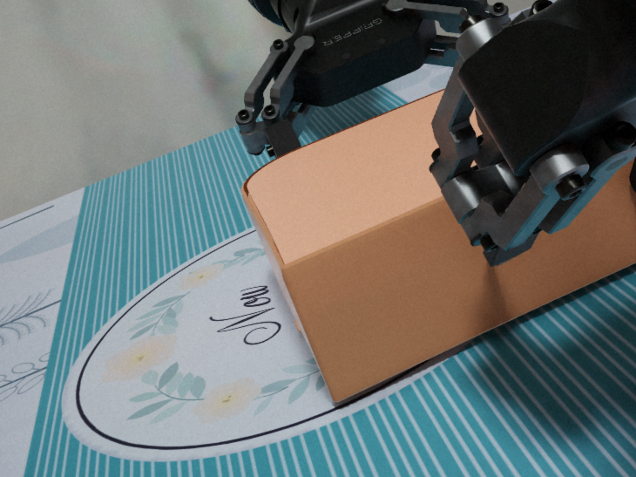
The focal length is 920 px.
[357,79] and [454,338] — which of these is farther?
[357,79]

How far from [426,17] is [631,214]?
0.204 meters

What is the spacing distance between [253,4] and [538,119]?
0.398 meters

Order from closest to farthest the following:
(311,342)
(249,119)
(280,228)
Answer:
1. (311,342)
2. (280,228)
3. (249,119)

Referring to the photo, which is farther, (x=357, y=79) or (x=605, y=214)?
(x=357, y=79)

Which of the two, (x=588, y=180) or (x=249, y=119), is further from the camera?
(x=249, y=119)

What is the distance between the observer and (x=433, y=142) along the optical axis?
0.345m

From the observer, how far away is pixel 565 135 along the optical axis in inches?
6.80

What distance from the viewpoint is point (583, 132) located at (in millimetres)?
176

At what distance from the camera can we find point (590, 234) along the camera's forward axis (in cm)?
30.3

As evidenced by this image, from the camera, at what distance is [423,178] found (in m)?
0.312

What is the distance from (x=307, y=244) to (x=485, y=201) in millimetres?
94

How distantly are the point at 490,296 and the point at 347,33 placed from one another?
0.223 meters

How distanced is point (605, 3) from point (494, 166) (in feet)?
0.226

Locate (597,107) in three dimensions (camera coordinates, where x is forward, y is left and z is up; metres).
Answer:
(0.169, -0.051, 0.024)

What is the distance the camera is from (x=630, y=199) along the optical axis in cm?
30.3

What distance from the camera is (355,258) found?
28.6 cm

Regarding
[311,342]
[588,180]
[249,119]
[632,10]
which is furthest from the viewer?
[249,119]

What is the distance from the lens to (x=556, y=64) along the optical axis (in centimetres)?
17.1

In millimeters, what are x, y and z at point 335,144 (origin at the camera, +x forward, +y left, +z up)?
(391, -8, 40)

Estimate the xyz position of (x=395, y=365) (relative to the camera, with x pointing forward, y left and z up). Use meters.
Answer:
(0.301, -0.025, -0.041)

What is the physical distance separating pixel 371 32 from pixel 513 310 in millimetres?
219

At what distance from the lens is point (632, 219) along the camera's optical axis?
1.000ft
